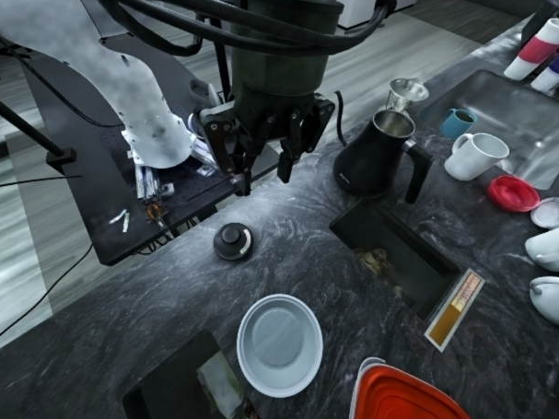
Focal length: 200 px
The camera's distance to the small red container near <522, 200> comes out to 498 mm.
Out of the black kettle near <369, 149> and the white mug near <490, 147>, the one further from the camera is the white mug.
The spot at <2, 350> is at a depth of 308 mm.
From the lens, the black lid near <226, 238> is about 369 mm away.
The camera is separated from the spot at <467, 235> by 451 mm.
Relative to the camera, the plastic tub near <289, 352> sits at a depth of 326 mm.
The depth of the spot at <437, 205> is 485 mm.
